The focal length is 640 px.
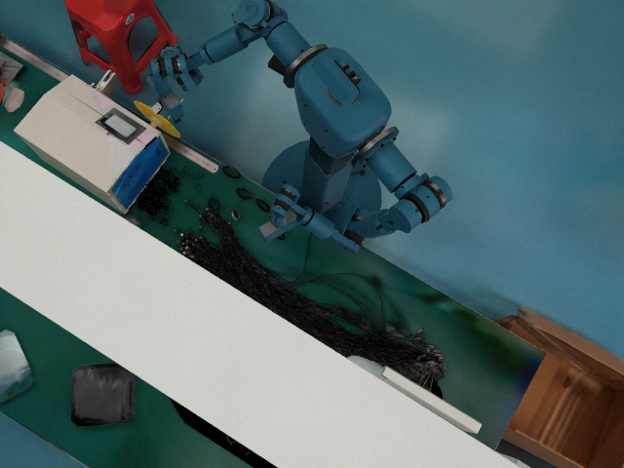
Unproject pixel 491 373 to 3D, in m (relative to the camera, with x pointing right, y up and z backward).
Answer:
(0.658, -0.512, -2.349)

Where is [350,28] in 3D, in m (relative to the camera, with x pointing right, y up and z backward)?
(0.207, 1.105, -3.457)

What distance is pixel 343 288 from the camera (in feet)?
7.871

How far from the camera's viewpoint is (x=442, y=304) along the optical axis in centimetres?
239.9

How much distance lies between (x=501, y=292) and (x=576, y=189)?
26.89 inches

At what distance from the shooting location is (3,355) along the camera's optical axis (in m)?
2.269

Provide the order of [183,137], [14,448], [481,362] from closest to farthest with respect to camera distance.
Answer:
[481,362] < [14,448] < [183,137]

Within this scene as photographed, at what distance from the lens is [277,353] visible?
1734 millimetres

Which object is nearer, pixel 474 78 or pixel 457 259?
pixel 457 259

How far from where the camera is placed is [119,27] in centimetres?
289.4

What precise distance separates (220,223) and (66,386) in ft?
2.612

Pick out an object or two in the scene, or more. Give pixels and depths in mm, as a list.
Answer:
- red plastic stool (105,21): 2865 mm

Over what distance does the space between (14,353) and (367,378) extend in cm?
132.0

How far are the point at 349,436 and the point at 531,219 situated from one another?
6.443 feet

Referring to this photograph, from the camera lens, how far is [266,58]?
133.75 inches

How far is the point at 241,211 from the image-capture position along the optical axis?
244.9 cm

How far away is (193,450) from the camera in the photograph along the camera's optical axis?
2248 mm

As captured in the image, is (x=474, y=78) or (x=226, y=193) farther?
(x=474, y=78)
